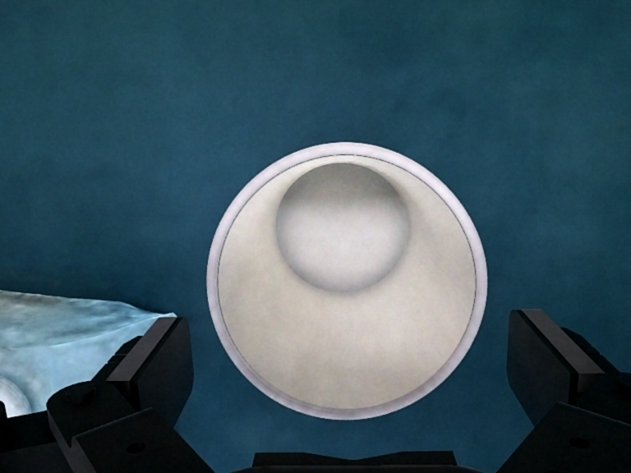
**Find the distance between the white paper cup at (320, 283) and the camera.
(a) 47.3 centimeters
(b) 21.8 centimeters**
(b) 21.8 centimeters

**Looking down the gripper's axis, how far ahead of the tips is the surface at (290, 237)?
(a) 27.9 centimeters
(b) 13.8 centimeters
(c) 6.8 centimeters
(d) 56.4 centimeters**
(c) 6.8 centimeters

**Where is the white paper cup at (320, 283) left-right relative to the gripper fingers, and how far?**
Left by 1.0 centimeters.

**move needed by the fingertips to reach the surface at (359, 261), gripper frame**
Right by 0.6 centimeters / up by 0.2 centimeters / forward by 6.8 centimeters.

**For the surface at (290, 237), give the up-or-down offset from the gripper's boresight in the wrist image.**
Up by 1.2 centimeters.

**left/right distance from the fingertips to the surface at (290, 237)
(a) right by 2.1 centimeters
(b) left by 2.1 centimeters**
(b) left by 2.1 centimeters

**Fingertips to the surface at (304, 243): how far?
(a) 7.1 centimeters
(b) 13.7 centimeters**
(a) 7.1 centimeters

